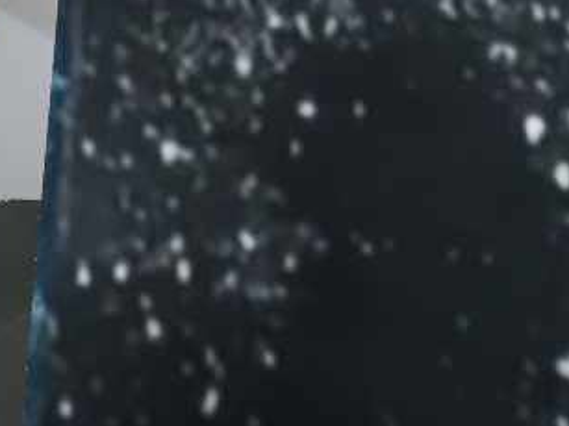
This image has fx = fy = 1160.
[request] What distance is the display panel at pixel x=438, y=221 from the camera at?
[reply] 14.3 cm
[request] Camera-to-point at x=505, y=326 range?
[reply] 14.0 cm
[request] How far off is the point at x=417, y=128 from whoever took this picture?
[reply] 14.6 cm
